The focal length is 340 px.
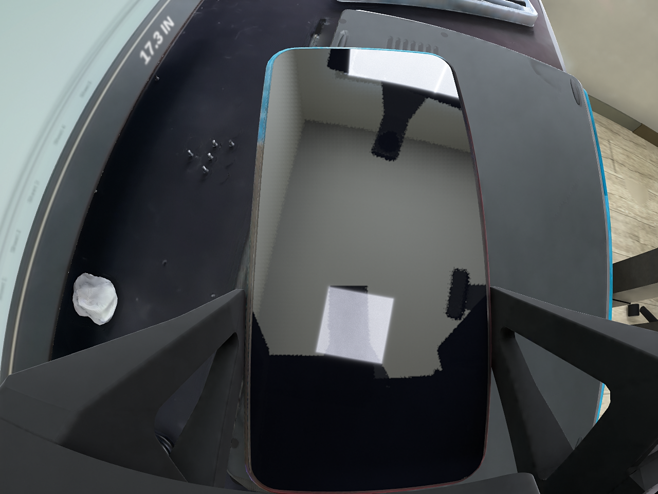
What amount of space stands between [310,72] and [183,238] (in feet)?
0.488

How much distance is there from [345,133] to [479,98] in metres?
0.163

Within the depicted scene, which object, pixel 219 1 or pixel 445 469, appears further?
pixel 219 1

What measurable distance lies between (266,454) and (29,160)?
0.142 m

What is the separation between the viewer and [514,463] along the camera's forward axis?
0.495ft

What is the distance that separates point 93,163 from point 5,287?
0.222 feet

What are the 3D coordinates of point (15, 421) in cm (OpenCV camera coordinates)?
(-3.8, 2.1, 2.4)

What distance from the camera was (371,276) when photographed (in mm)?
100

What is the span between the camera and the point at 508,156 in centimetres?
20.2

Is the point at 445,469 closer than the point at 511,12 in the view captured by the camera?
Yes

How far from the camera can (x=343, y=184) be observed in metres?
0.107

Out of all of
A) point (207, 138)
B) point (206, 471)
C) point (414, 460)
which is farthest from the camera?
point (207, 138)

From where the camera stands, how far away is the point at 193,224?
8.64 inches

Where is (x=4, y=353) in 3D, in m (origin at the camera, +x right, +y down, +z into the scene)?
(-0.130, 0.042, 0.085)

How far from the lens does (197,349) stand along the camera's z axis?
0.211 ft

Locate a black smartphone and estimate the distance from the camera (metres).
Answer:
[412,296], 0.099 metres

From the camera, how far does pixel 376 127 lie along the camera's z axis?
0.369 feet

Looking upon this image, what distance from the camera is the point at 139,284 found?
20.8 cm
